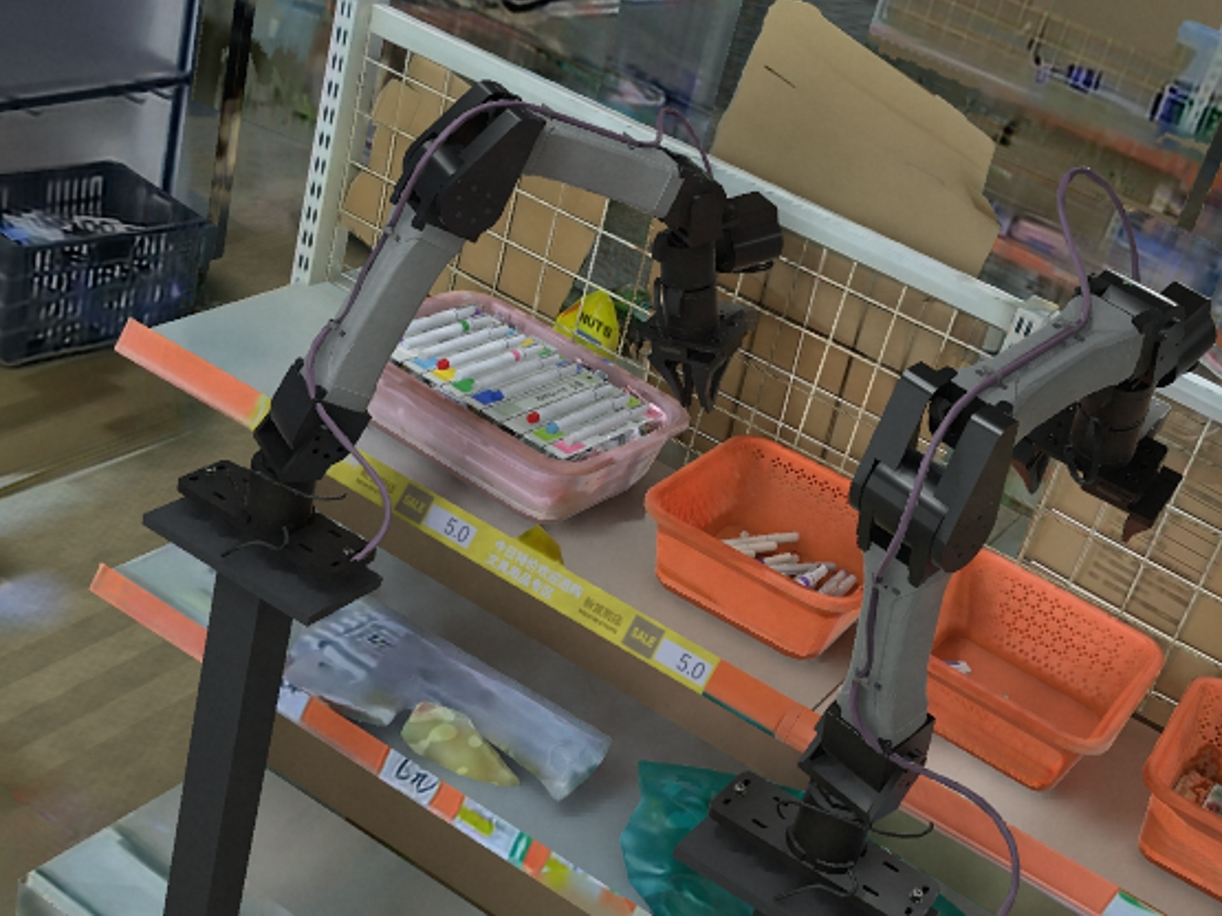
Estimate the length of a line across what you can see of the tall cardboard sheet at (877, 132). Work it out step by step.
Real span ≈ 16.9 cm
Edges: (839, 215), (905, 75)
Span in pixels = √((905 − 839)² + (215 − 75)²) = 155 px
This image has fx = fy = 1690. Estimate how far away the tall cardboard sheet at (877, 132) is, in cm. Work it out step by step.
Depth = focal length × real span ÷ span in pixels = 1690 × 16.9 ÷ 155 = 184.3 cm
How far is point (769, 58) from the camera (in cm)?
182.7
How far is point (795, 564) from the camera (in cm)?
185.0
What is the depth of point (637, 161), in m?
1.606
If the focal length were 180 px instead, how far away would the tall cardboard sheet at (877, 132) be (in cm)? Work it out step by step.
Depth = focal length × real span ÷ span in pixels = 180 × 16.9 ÷ 155 = 19.6 cm
